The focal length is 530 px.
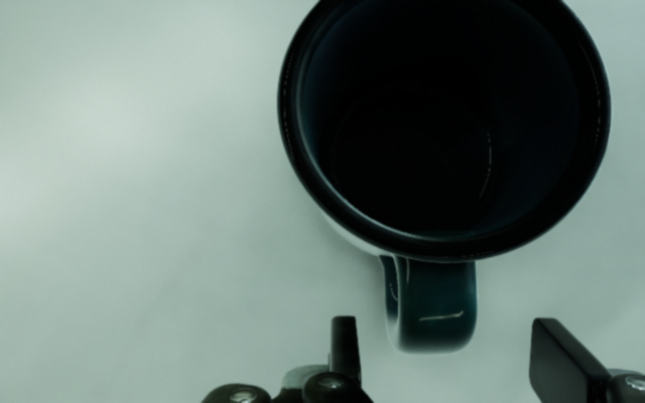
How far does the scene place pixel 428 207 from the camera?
24.3 cm

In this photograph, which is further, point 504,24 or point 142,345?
point 142,345

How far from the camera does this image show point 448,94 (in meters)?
0.251

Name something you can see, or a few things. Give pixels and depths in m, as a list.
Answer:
- dark teal mug (475, 146): 0.247 m

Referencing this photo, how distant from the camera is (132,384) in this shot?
24.4 cm

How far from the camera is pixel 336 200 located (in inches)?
6.32

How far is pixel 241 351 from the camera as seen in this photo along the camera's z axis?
24.5 cm

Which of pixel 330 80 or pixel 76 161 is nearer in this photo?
pixel 330 80

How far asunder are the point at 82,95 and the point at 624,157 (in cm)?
27.3

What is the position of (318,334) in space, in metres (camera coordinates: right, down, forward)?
(-0.002, 0.062, 0.245)

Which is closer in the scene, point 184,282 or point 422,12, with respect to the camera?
point 422,12

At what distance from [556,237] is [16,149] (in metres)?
0.270

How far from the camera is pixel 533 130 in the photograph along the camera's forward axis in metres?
0.206

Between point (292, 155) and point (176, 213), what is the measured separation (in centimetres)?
11.5

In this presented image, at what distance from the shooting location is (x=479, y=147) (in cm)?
24.7

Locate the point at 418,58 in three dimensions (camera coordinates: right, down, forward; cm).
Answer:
(4.3, -6.4, 23.6)

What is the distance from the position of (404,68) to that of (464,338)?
0.130m

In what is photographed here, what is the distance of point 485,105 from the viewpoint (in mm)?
243
